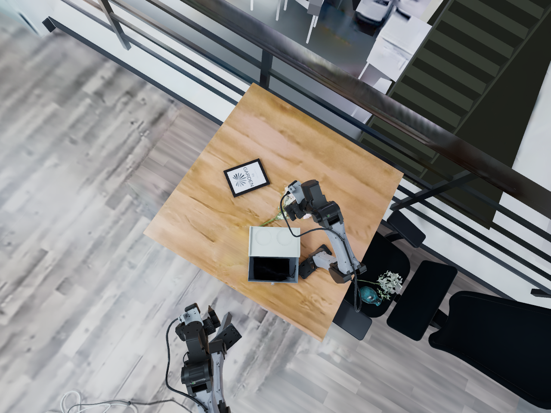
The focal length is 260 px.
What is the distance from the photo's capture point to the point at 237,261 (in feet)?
4.265

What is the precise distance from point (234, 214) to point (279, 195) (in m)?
0.250

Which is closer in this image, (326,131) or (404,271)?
(326,131)

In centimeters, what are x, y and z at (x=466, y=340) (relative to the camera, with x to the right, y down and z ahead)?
(95.0, 66.9, 131.6)

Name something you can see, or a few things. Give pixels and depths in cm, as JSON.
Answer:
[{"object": "teal vase", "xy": [370, 298], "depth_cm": 156.3}, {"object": "black drawstring pouch", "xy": [277, 273], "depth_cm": 126.4}]

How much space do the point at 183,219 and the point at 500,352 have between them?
62.60 inches

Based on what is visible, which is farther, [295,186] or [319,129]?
[319,129]

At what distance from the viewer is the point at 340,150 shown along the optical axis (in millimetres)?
1492

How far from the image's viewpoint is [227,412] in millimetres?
863

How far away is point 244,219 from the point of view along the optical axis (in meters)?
1.348

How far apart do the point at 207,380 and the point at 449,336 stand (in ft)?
4.341

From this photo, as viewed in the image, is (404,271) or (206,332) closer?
(206,332)

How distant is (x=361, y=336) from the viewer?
1394 mm

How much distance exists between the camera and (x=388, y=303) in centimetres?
166.1

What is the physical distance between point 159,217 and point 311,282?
2.671ft

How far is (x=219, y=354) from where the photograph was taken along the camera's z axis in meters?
1.051

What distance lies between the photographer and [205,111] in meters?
2.212

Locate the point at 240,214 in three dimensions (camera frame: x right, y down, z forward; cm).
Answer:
(-17.9, 4.3, 135.0)
